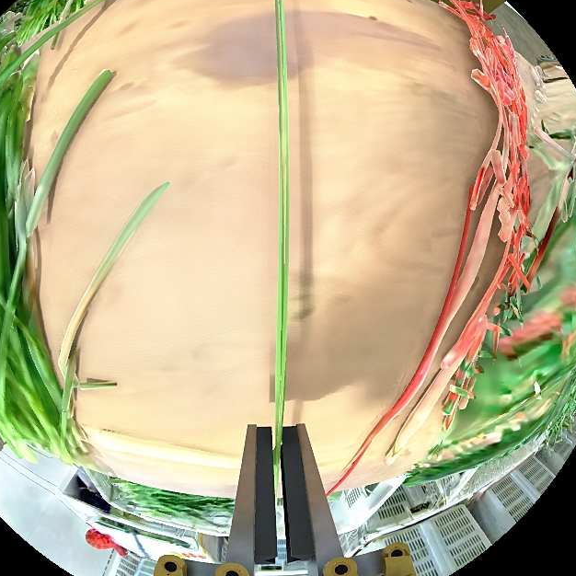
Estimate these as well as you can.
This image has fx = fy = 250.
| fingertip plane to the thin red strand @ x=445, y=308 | 3.2cm. |
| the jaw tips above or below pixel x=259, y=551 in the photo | Above. |
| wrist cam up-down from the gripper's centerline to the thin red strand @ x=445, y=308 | Up: 5.7cm. |
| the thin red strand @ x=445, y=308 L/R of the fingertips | Right. |
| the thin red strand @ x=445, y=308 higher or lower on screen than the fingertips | Higher. |
